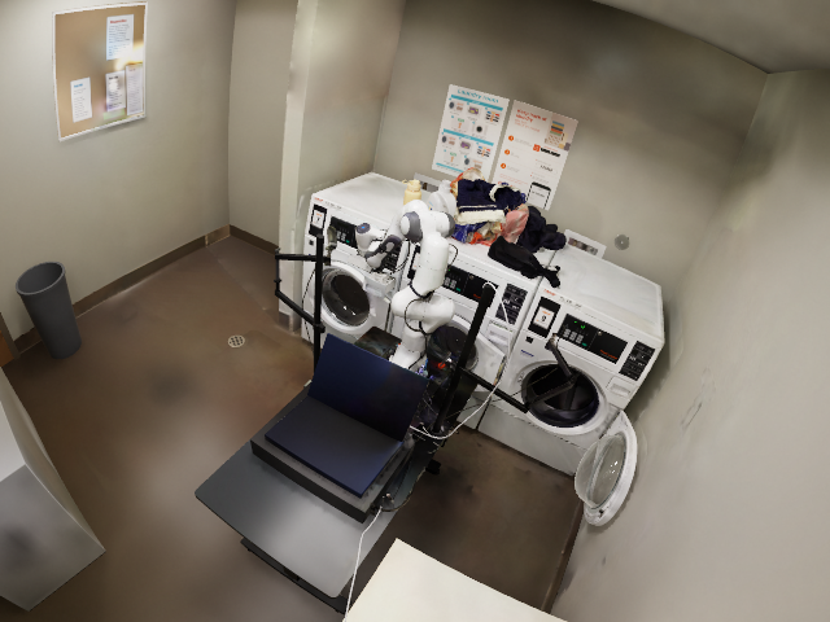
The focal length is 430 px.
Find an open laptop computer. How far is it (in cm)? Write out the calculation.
Pixel: (368, 393)
Edges: (318, 474), (388, 360)
Size in the image = sqrt((388 - 318)^2 + (474 - 360)^2) = 134 px
Real size ≈ 44.8 cm
Depth = focal length * real size / size in the image = 430 * 44.8 / 134 = 143.8 cm
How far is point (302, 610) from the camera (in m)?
1.596
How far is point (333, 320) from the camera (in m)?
2.699
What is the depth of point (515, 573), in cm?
192.0
